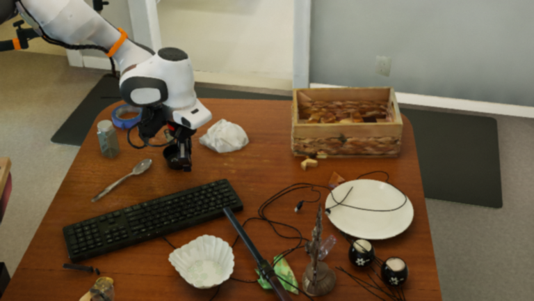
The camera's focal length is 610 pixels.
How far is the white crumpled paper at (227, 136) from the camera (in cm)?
191.7
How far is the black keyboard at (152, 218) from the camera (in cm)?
153.5
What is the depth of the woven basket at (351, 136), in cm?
170.8
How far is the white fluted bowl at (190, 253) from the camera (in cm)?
142.3
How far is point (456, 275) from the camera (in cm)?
241.2
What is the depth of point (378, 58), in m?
3.258
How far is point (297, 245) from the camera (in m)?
1.523
